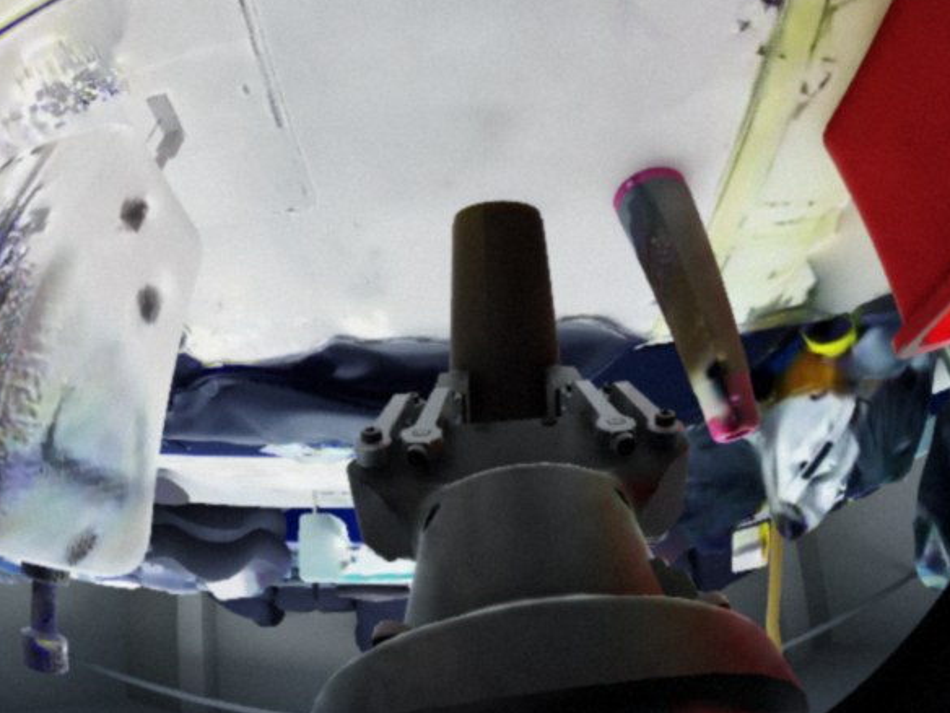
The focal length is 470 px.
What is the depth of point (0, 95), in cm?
16.0
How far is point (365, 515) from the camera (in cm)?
11.3
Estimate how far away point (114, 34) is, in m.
0.160
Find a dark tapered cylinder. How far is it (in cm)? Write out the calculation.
Position in the image: (493, 269)
Endpoints: (450, 315), (554, 306)
Size in pixels = sqrt((554 - 450)^2 + (315 - 306)^2) = 104 px
Actual size ≈ 4.8 cm
Distance = focal length * actual size / size in pixels = 470 * 4.8 / 104 = 21.7 cm
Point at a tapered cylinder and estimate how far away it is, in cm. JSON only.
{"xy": [714, 373], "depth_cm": 21.3}
